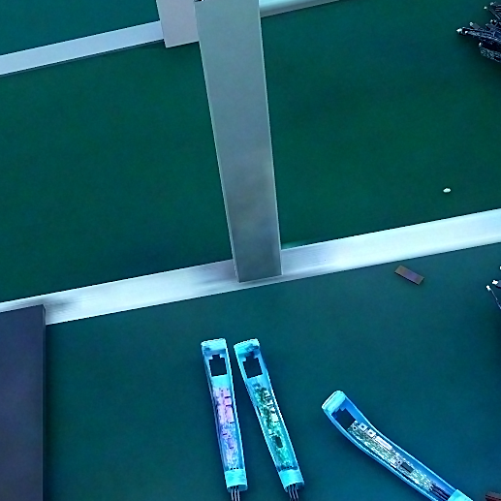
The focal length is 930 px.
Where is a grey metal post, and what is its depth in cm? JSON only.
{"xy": [256, 229], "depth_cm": 100.9}
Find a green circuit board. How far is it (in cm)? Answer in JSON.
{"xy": [356, 431], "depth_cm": 92.9}
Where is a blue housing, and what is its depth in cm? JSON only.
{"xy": [334, 401], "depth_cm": 92.5}
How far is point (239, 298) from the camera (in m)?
1.069
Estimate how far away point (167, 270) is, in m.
1.121
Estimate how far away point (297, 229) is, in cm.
111.9
